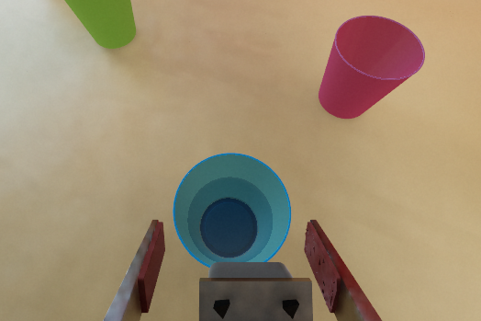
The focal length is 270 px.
Compared with the fingertips, the green plastic cup at (102, 5) sits off to the side by 133 millimeters left.
For the fingertips to be even with the green plastic cup at (102, 5), the arm must advance 176 millimeters.
The three-part move needed to put the fingertips on the magenta plastic cup at (361, 56) is 143 millimeters right, 101 millimeters up and 165 millimeters forward.
To center the spot at pixel (170, 9) on the tool axis, the gripper moves 79 millimeters left and 161 millimeters up.
To point right at the green plastic cup at (102, 5), the image-frame shift for the gripper is up.
Relative to the end effector, the spot at pixel (441, 177) falls on the right.
The lateral shift required before the jaws line up with the blue plastic cup at (224, 195) is 5 millimeters left.
